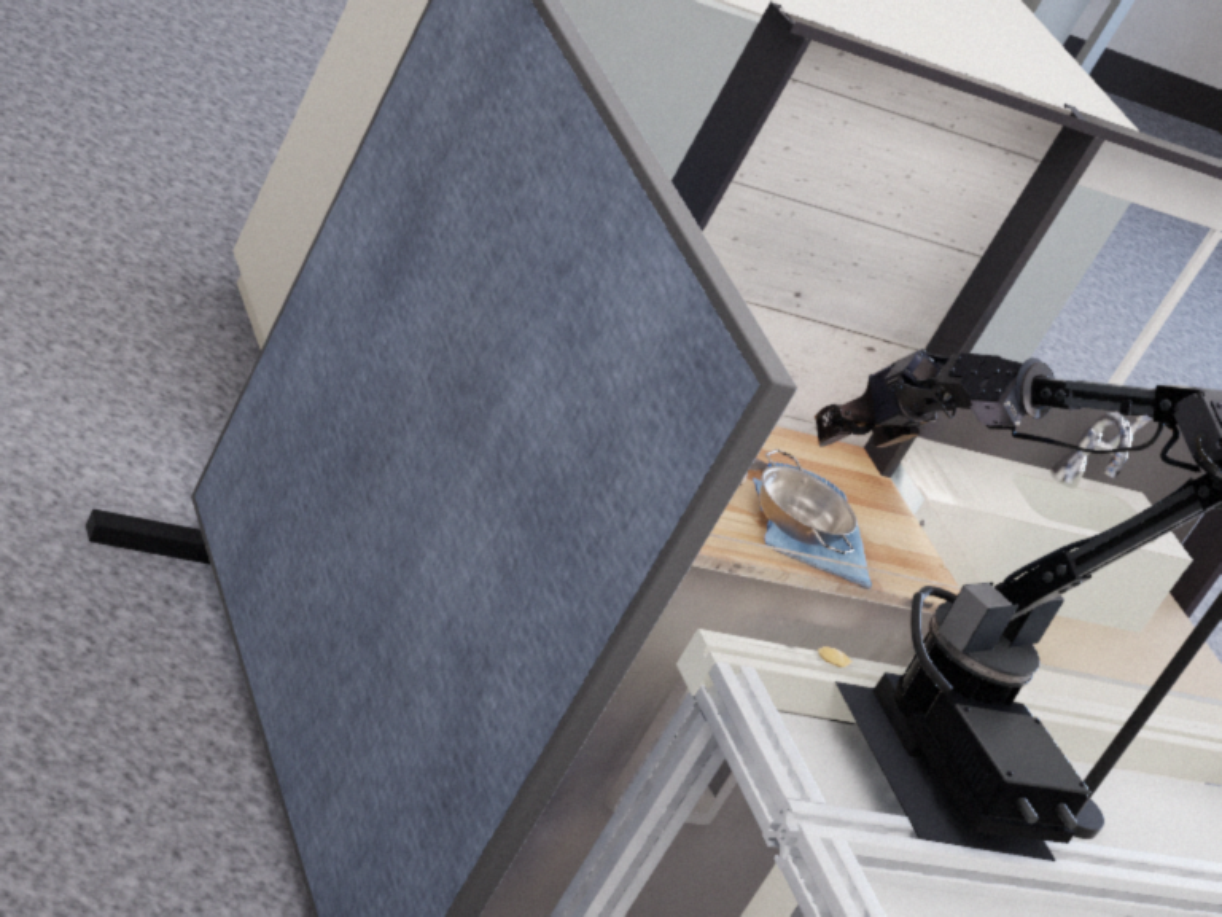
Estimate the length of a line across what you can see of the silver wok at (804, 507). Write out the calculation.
Real size ≈ 11.1 cm
Edges: (762, 472), (854, 548)
Size in pixels = √((854 - 762)² + (548 - 472)²) = 119 px
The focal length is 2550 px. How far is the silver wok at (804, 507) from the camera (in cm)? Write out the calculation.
Depth = focal length · real size / size in pixels = 2550 · 11.1 / 119 = 237.9 cm
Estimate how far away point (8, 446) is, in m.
2.827
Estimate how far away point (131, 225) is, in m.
3.372
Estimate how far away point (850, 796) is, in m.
2.084
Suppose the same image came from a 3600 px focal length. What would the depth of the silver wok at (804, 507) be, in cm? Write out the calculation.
Depth = focal length · real size / size in pixels = 3600 · 11.1 / 119 = 335.8 cm
